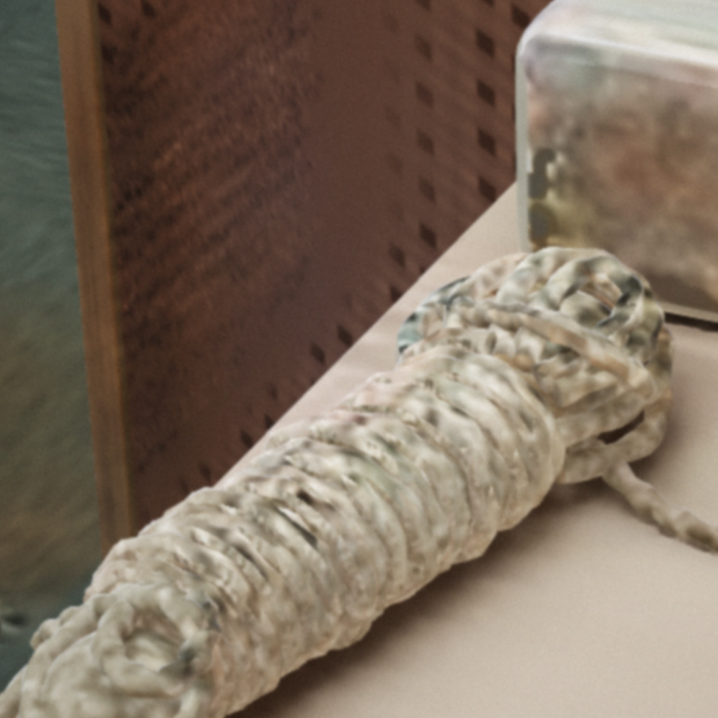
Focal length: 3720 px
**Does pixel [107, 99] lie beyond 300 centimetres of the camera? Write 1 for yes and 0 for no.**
0

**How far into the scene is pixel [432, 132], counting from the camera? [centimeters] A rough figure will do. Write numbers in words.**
one hundred thirty centimetres

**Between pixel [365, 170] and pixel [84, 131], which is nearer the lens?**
pixel [365, 170]

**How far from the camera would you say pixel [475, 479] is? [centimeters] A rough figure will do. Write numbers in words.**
sixty-two centimetres

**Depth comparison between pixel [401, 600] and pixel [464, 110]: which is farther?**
pixel [464, 110]

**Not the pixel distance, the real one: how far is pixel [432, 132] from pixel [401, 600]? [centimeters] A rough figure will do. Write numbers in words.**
sixty-nine centimetres

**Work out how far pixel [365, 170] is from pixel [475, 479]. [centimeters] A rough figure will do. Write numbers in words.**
seventy-five centimetres

